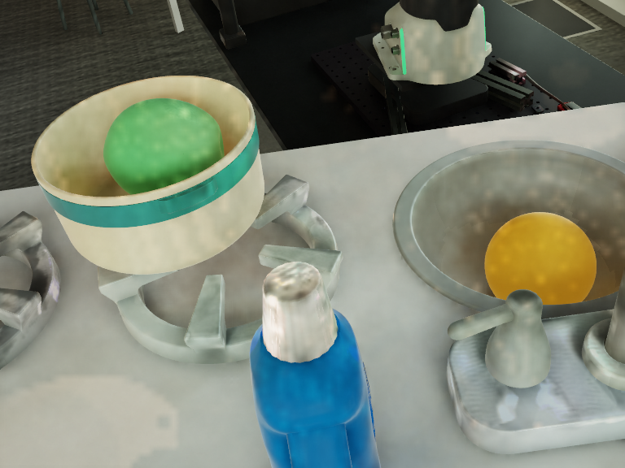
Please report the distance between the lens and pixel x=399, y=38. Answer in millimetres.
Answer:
The camera is 1127 millimeters from pixel x=399, y=38.
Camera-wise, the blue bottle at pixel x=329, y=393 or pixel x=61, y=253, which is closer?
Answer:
It looks like the blue bottle at pixel x=329, y=393 is nearer.
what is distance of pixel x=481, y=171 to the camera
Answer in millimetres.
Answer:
Its depth is about 477 millimeters.
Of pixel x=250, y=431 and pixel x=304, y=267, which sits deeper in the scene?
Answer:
Probably pixel x=250, y=431.
